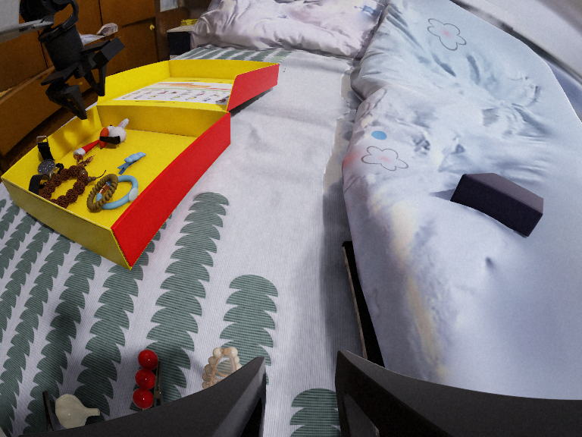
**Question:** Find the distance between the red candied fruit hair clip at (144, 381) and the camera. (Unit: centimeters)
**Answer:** 15.1 cm

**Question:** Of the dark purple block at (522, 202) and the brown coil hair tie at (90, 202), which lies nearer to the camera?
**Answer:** the dark purple block

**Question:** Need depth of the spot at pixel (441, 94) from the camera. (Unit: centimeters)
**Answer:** 51.4 cm

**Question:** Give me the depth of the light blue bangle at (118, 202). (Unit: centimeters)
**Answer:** 27.9 cm

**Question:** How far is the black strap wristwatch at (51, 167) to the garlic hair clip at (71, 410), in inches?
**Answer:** 16.0 in

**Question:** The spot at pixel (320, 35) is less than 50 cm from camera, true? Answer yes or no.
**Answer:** no

